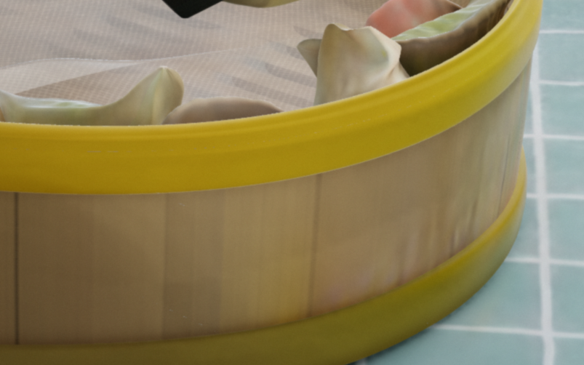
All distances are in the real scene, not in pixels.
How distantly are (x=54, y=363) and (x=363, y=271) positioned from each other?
81mm

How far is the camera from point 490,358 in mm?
671

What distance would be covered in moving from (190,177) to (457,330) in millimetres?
101

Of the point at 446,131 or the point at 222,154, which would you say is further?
the point at 446,131

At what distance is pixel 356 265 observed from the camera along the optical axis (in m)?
0.656

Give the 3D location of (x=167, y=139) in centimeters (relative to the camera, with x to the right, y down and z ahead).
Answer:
(-2.9, -1.0, 61.4)

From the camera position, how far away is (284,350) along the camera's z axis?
65.0 cm

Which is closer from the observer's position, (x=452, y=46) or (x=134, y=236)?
(x=134, y=236)

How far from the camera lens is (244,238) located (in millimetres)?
632

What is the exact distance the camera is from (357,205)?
2.123 ft

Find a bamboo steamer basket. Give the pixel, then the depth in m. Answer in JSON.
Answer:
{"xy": [348, 231], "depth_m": 0.649}

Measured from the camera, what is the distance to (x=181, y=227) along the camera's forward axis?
625mm

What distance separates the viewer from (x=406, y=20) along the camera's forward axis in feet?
2.400

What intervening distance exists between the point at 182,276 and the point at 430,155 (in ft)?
0.237

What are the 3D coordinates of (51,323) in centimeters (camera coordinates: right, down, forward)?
(-5.7, 3.3, 63.1)

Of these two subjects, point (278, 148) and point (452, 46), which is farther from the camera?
point (452, 46)

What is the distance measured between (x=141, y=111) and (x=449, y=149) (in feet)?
0.254

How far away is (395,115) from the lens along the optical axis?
0.642m
